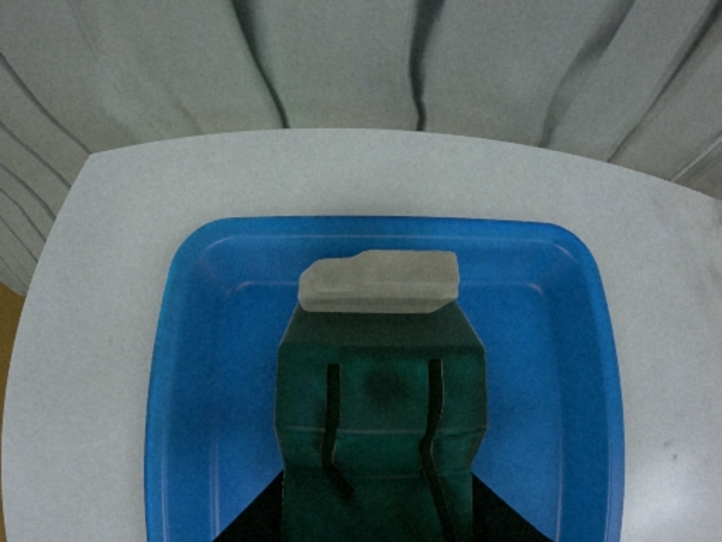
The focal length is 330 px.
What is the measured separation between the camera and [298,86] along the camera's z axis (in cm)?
24.7

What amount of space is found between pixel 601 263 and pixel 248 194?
10.19 inches

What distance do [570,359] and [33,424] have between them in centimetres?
37.7

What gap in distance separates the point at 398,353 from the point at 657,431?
23.4 centimetres

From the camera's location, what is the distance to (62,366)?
158 mm

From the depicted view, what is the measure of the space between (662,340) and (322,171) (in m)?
0.287

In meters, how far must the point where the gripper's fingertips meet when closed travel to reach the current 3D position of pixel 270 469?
0.087

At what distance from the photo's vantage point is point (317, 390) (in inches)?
2.37

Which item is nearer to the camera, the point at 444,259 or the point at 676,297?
the point at 444,259

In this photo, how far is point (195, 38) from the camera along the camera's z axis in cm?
18.6

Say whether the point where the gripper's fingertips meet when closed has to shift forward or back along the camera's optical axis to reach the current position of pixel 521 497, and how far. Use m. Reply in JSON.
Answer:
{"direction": "forward", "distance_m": 0.049}

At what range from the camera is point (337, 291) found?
67mm

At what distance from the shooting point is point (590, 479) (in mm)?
120

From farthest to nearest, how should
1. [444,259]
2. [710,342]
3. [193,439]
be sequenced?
[710,342] → [193,439] → [444,259]

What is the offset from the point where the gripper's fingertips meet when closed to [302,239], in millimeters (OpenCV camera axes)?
(-35, -77, 88)

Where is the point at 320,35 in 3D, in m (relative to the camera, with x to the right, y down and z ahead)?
(-0.029, -0.172, 0.194)

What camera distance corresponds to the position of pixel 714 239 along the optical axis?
20.6 cm

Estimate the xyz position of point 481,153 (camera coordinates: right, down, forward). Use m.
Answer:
(0.094, -0.092, 0.231)

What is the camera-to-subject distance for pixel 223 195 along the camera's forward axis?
0.214m

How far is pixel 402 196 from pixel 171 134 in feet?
0.893

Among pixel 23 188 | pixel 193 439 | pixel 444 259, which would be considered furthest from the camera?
pixel 23 188

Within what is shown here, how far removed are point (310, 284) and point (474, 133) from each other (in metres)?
0.266

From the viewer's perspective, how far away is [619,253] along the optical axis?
0.196 m

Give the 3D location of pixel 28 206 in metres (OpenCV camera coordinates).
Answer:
(-0.689, -0.133, 0.412)

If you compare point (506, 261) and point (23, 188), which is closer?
point (506, 261)

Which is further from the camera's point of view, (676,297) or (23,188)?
(23,188)

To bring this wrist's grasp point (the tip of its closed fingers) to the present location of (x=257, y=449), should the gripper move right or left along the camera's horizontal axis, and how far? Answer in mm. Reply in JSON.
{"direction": "left", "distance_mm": 57}
